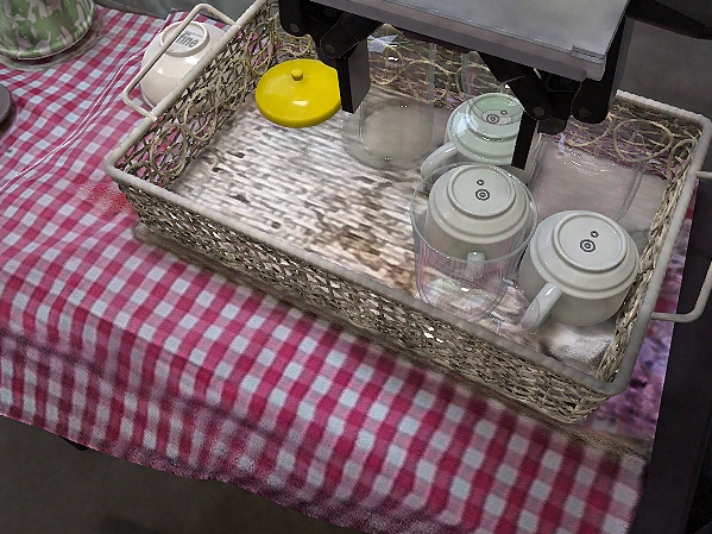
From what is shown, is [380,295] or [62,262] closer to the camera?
[380,295]

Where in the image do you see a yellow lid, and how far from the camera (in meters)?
(296, 107), 0.597 meters

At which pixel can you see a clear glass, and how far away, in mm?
(476, 212), 426 mm

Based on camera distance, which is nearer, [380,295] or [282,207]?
[380,295]

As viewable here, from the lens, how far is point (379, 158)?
582 mm

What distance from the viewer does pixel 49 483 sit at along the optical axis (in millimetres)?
1187

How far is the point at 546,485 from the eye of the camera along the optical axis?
43.0 cm

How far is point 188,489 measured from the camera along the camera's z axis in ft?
3.841

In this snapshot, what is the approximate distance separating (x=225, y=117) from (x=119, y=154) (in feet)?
0.442

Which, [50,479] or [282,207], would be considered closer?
[282,207]

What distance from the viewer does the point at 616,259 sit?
44.7 cm

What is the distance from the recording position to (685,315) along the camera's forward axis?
15.41 inches

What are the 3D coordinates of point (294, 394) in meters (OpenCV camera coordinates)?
(-0.045, 0.093, 0.472)

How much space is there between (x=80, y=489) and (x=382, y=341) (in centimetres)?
93.5

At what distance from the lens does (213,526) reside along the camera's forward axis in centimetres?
113.5

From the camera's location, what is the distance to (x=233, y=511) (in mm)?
1146

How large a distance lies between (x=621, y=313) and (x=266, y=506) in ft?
2.807

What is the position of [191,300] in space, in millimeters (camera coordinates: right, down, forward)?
(-133, 27, 518)

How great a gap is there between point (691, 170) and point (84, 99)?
0.603 meters

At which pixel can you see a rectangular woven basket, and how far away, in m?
[321,233], 0.541 m
